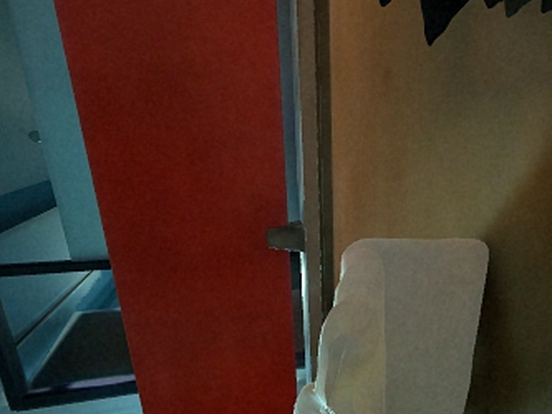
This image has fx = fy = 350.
Operator: How far away does the spot at (395, 302) sit from the point where this was shot in cm?
Robot: 14.2 centimetres.
Operator: More than 7.4 centimetres between the camera and the spot at (522, 134)? True or false?
Robot: True.
Operator: Compute the depth of the spot at (365, 22) in camera coordinates. Measure in cm.
Robot: 38.8 centimetres.
Operator: How far off is the spot at (290, 346) from the spot at (395, 302) in cm?
Robot: 62.3 centimetres.
Operator: Guess how far the spot at (156, 292) is from the lens. Measure in cm.
Robot: 68.8 centimetres.
